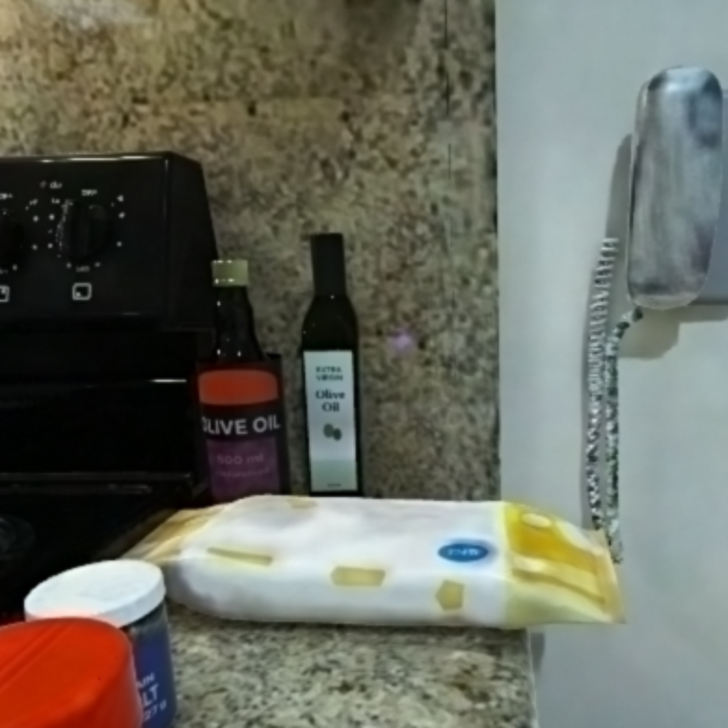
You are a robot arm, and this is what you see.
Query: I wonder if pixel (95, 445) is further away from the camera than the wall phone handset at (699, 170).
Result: Yes.
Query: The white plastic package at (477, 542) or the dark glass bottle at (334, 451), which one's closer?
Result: The white plastic package.
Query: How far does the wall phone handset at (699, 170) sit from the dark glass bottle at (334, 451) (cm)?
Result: Around 39.3cm.
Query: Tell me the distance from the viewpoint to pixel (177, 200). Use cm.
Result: Around 62.7cm.
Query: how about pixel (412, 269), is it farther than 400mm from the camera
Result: Yes.
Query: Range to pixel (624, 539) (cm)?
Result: Around 68.4cm.
